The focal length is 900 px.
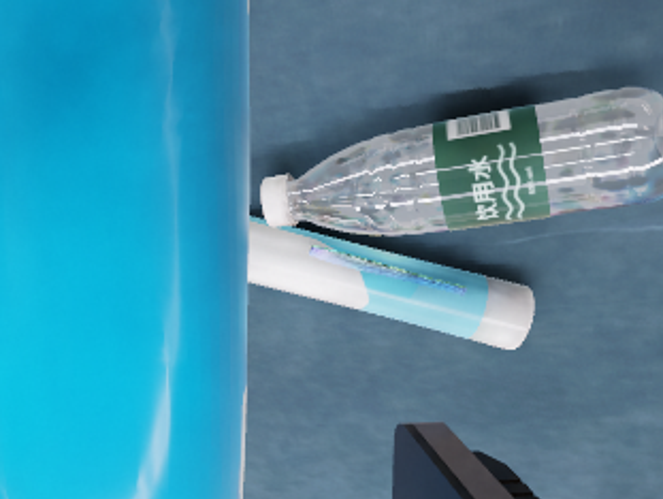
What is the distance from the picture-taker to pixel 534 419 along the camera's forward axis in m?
0.78

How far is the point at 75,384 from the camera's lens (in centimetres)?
14.2

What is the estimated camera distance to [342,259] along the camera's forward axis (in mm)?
605

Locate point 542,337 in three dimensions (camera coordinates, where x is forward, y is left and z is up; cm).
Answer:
(70.6, -14.9, -6.5)

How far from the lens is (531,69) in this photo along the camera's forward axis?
0.54 metres

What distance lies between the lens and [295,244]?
60.8cm

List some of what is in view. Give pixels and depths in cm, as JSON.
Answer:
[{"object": "clear bottle", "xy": [421, 167], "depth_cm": 52.9}, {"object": "blue detergent bottle", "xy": [109, 355], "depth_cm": 14.3}]

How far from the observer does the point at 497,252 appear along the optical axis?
0.65 metres

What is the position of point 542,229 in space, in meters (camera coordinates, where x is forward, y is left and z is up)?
(0.630, -0.133, 0.013)

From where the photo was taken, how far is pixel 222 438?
0.524 ft

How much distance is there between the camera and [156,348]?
0.476 feet

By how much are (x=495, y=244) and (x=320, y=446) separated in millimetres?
286
